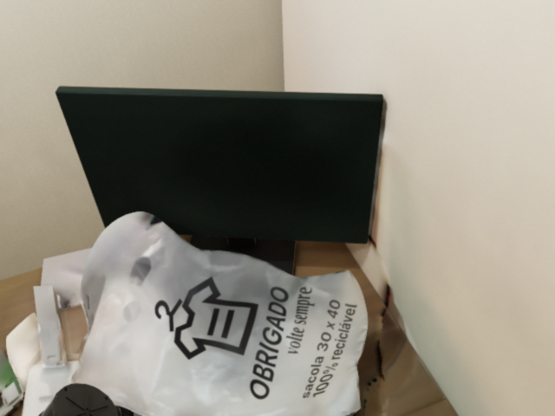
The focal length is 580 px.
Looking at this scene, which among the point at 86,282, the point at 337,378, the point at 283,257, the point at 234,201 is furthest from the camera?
the point at 283,257

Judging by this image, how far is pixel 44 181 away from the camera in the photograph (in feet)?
3.364

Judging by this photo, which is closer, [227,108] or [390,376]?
[227,108]

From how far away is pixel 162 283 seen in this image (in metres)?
0.782

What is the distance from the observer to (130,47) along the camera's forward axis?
36.29 inches

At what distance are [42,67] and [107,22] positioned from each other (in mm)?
122

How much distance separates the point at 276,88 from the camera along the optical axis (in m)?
1.087

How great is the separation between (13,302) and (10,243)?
0.521ft

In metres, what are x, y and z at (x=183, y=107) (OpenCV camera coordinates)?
(-0.124, -0.133, 0.759)

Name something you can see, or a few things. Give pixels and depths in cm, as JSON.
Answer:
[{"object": "cream folded paper", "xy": [26, 341], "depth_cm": 89.0}, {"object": "white box", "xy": [43, 304], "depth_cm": 93.2}]

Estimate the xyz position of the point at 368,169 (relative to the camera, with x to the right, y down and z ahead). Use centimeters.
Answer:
(12.7, -5.4, 80.5)

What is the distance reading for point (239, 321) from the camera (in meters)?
0.756

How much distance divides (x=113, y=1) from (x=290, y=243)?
0.486m

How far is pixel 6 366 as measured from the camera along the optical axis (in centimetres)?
86.8

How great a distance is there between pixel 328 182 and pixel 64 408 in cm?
46.1

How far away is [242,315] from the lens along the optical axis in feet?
2.488

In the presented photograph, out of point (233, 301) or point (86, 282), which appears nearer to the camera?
point (233, 301)

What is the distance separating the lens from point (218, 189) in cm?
86.1
